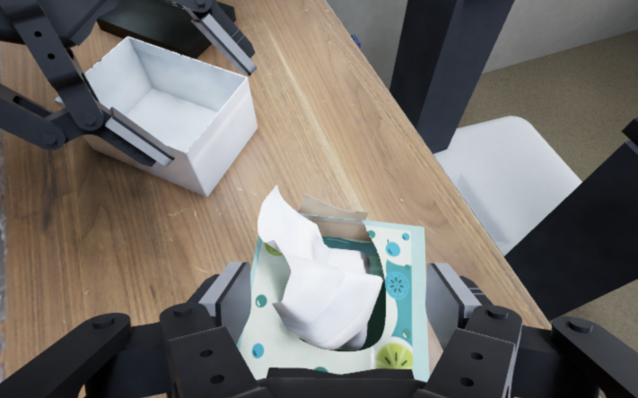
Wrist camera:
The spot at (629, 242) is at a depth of fifty centimetres.
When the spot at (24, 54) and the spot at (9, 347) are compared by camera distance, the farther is the spot at (24, 54).
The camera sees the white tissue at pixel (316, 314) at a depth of twenty centimetres.
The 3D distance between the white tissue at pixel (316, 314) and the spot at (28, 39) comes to eighteen centimetres.
